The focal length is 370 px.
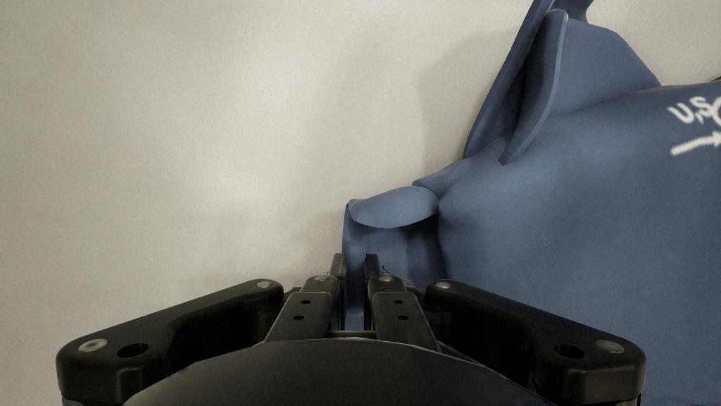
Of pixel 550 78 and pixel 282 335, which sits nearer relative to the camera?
pixel 282 335

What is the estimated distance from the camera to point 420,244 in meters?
0.187

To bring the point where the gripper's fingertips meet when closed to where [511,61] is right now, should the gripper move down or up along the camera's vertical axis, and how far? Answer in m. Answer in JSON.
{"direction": "up", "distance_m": 0.088}

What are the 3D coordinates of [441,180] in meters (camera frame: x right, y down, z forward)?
(0.035, -0.010, 0.160)

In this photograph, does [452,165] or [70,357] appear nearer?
[70,357]

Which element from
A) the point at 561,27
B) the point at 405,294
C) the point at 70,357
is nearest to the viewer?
the point at 70,357

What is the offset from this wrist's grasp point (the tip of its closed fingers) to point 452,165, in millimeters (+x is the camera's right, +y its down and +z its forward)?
(46, -51, 3)

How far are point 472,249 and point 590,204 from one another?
0.048 metres

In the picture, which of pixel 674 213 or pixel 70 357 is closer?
pixel 70 357

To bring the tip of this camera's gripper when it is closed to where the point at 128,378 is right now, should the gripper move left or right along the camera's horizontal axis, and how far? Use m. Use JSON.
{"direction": "left", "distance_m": 0.044}

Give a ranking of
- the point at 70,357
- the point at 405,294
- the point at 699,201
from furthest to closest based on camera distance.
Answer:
the point at 699,201
the point at 405,294
the point at 70,357

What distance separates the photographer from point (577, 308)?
0.160m

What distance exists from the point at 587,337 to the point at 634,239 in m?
0.093

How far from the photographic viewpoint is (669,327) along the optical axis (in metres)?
0.162

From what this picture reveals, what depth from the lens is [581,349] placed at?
3.14 inches

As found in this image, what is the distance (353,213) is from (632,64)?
0.473 feet

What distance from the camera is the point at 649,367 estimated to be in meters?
0.163

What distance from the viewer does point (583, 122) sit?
6.11 inches

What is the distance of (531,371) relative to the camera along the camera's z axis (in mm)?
86

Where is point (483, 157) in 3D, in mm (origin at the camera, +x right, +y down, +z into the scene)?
(53, -20, 160)

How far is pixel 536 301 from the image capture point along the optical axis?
158mm

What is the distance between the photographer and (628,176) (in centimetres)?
14.2

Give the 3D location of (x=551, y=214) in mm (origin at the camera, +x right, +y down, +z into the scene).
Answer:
(77, 5, 148)

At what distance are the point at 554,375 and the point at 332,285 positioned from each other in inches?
2.57

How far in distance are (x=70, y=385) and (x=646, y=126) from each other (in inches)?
7.68

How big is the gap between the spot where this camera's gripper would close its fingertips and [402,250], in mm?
28

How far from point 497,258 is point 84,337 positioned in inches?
5.37
